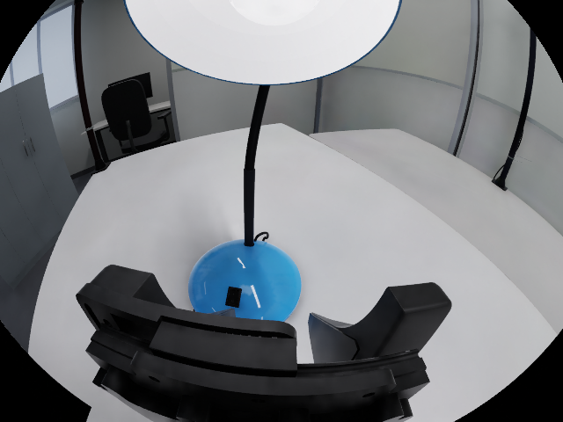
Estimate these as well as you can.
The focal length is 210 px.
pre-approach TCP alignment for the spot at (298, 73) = Right by 1.7 centimetres and up by 16.5 centimetres.
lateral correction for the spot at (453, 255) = Right.
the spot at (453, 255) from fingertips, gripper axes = Right by 30.7 centimetres, down by 4.9 centimetres and forward by 12.9 centimetres.
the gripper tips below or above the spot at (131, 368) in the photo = Above.
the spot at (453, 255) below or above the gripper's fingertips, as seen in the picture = Above.
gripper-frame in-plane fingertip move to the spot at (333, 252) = Right by 8.2 centimetres and down by 4.1 centimetres.
